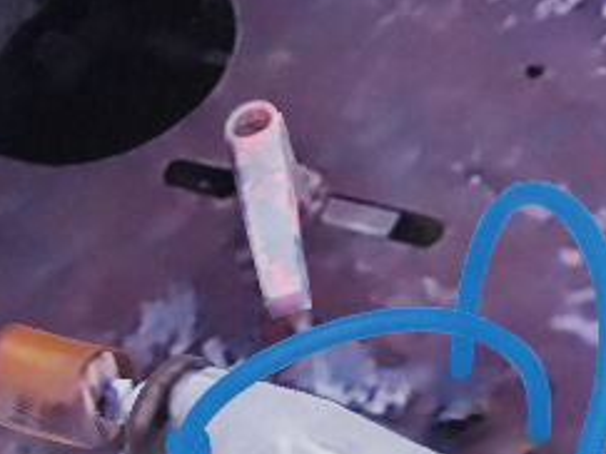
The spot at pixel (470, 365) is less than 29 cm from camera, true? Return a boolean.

false

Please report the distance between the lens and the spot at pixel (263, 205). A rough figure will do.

47 cm.

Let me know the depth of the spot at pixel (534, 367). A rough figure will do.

About 43 cm.

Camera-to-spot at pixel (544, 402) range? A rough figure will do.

About 44 cm from the camera.

